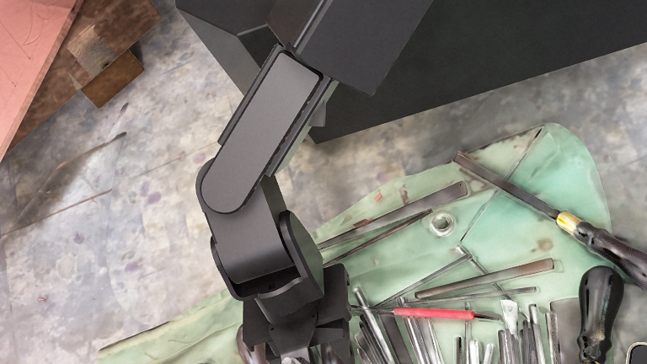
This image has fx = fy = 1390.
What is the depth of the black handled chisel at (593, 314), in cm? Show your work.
Actual size ≈ 3.4 cm
Edge pixels: (580, 314), (617, 315)
Size in pixels = √((617 − 580)² + (315 − 314)²) = 37 px
Distance = focal length × actual size ÷ size in pixels = 1390 × 3.4 ÷ 37 = 127.7 cm
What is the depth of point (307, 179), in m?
1.520
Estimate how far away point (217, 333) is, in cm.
144.6
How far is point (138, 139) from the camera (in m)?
1.636
